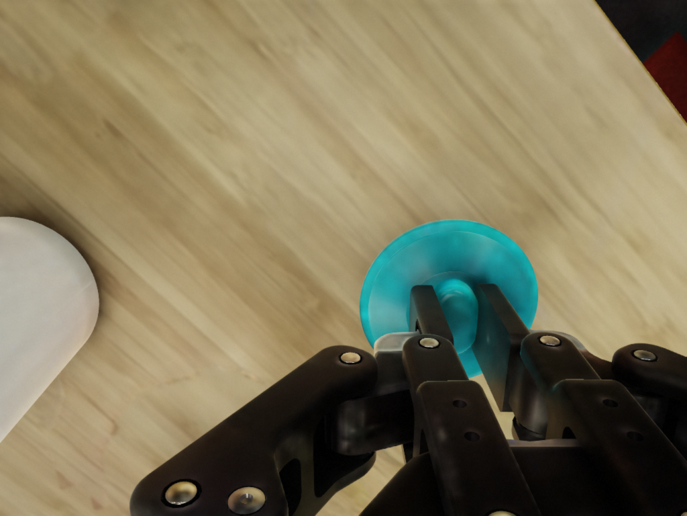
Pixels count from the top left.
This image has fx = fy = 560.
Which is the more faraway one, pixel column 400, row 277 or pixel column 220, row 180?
pixel column 220, row 180
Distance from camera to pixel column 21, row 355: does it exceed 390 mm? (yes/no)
no
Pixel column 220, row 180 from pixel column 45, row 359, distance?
86 mm
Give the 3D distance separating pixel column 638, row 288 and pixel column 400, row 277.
114 mm
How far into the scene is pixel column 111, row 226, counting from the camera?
219 mm
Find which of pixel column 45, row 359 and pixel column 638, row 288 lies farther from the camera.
pixel column 638, row 288
